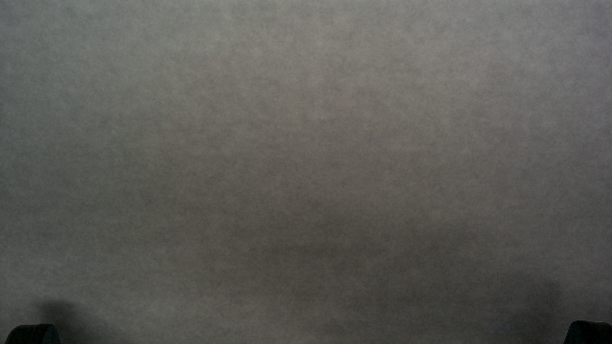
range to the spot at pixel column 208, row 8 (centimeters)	8.5
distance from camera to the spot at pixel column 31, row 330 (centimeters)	10.9
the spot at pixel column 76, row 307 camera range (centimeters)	11.9
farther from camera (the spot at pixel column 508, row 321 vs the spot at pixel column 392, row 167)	spot at pixel column 508, row 321
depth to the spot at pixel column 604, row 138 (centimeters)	9.8
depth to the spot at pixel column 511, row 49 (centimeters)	8.9
